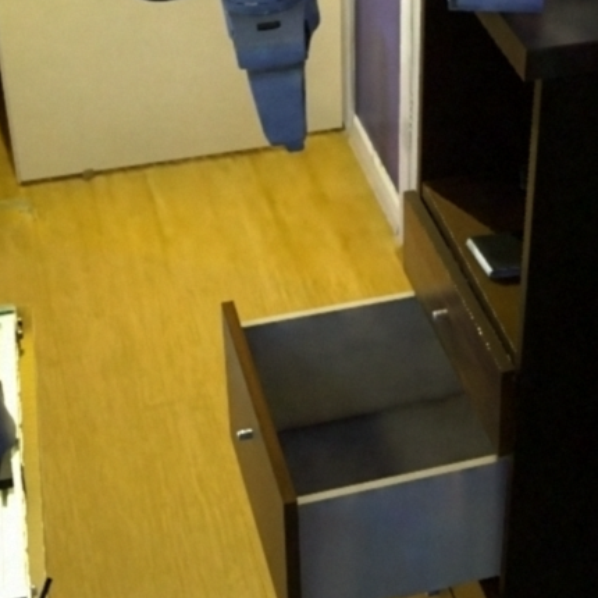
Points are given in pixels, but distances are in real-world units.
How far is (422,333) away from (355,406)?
0.138 m

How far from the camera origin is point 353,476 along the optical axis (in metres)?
1.915

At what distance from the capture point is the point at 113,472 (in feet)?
9.903

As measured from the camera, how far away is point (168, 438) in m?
3.085

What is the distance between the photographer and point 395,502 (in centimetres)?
166.4

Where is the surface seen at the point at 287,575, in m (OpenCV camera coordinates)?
(-0.011, 0.299, 1.667)

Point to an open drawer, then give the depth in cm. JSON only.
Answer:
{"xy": [493, 363], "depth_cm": 158.2}

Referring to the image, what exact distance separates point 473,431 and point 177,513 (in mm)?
1084

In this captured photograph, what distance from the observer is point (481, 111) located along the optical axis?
5.814ft

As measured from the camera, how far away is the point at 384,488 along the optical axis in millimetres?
1646

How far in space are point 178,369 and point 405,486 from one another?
64.62 inches

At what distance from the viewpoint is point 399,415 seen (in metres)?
1.998

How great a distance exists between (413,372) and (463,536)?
0.308m

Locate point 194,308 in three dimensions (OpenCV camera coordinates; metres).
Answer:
(-0.233, 0.019, 3.411)

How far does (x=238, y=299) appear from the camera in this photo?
342.9cm
